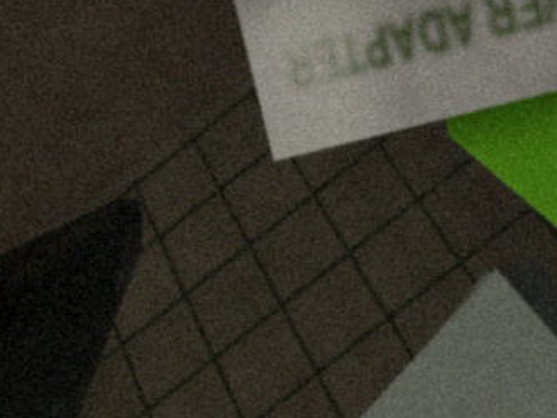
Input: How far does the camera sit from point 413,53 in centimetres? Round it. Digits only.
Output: 15
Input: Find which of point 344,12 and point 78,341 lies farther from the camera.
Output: point 344,12
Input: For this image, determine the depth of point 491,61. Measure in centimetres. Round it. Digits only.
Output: 15
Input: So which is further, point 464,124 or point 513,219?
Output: point 513,219
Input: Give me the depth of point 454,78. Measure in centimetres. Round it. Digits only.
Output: 15
